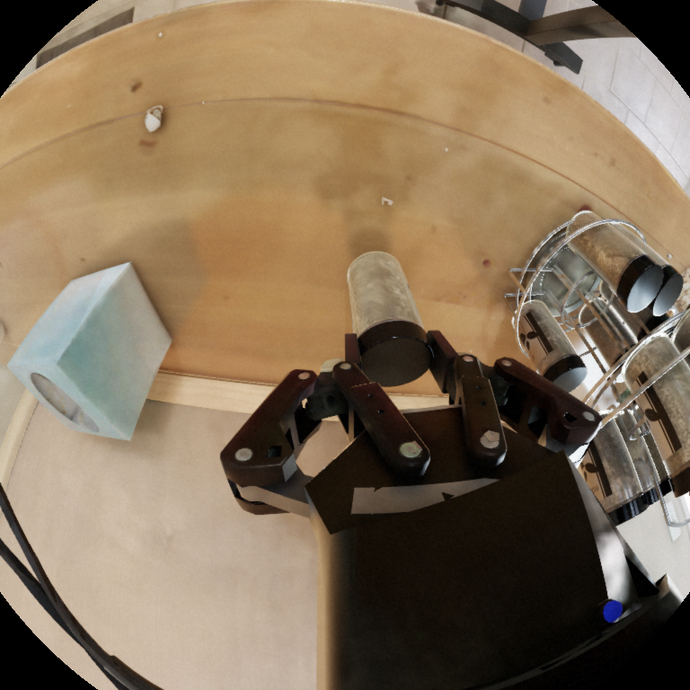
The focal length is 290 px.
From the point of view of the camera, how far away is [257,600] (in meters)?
0.193

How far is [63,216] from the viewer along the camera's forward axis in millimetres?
177

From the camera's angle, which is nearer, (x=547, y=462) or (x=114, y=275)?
(x=547, y=462)

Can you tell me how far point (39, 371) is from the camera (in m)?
0.144

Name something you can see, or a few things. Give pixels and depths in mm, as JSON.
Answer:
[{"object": "light blue box", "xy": [118, 334], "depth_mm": 210}, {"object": "spice jar", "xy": [386, 295], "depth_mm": 169}]

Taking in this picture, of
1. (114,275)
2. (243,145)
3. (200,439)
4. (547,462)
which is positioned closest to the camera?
(547,462)

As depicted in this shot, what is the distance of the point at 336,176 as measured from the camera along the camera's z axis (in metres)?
0.189

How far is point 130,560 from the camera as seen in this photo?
18.4 cm

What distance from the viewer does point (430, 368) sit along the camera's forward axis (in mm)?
164

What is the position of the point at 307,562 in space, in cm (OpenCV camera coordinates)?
(-3.6, 21.3, 22.9)

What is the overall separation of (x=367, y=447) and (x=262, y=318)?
0.742 ft

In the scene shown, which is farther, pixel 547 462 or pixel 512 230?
pixel 512 230

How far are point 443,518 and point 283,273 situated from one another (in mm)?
238

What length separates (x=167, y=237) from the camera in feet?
0.704

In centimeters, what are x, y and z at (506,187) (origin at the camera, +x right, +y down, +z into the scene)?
(13.0, -12.7, 18.8)

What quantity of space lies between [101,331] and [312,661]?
0.357 m

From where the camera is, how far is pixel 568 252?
216 millimetres

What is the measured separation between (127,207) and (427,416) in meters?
0.280
